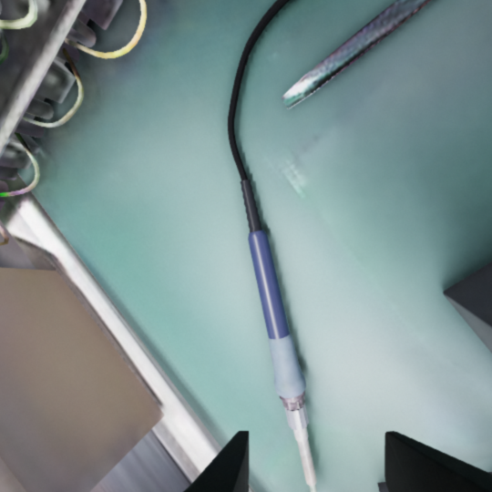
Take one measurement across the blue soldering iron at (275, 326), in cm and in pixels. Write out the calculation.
Real size ≈ 23.2 cm
Edge pixels: (241, 189), (317, 491)
Size in pixels = √((317 - 241)² + (491 - 189)²) = 311 px
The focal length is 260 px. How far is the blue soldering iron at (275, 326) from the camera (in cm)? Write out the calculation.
Depth = focal length × real size / size in pixels = 260 × 23.2 / 311 = 19.4 cm
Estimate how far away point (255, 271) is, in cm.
18.4
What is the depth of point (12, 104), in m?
0.187
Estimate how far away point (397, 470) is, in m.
0.064
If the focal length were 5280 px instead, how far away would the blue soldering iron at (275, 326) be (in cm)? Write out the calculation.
Depth = focal length × real size / size in pixels = 5280 × 23.2 / 311 = 393.9 cm
